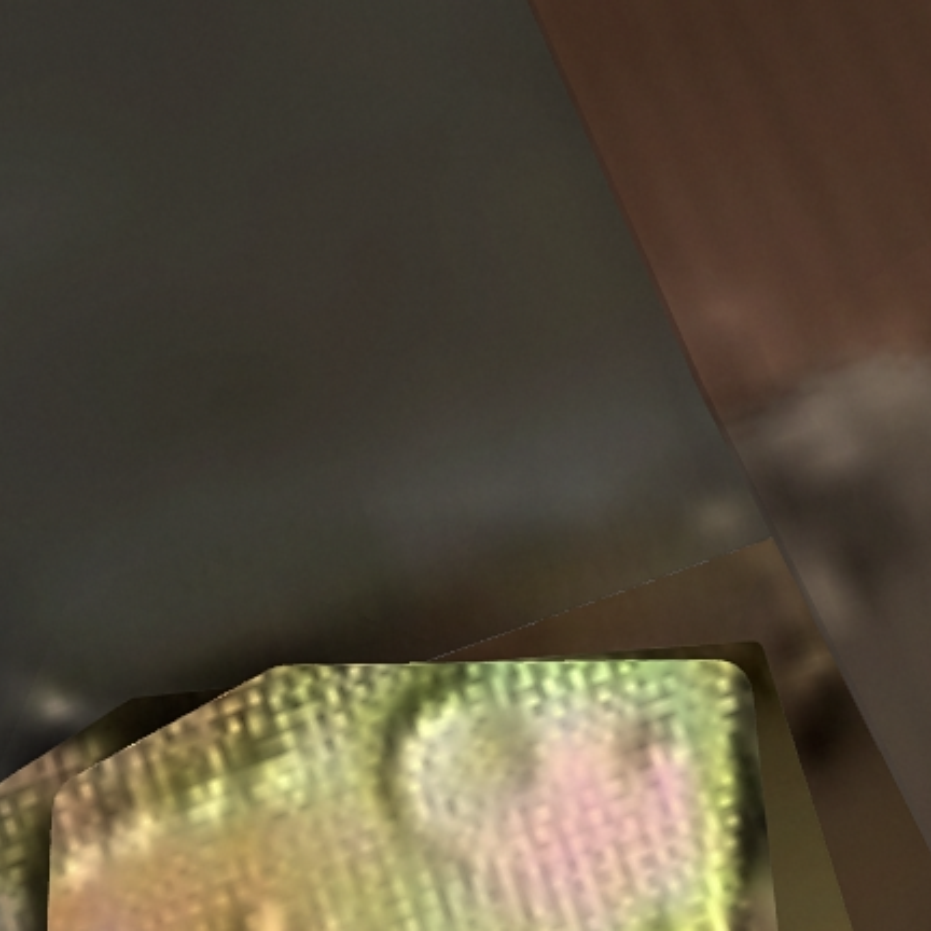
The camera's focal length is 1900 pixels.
Measure the gap from the fingertips to the surface at (417, 401).
[A] 1.2 in
[B] 1.9 in
[C] 0.7 in
[D] 0.4 in
-> B
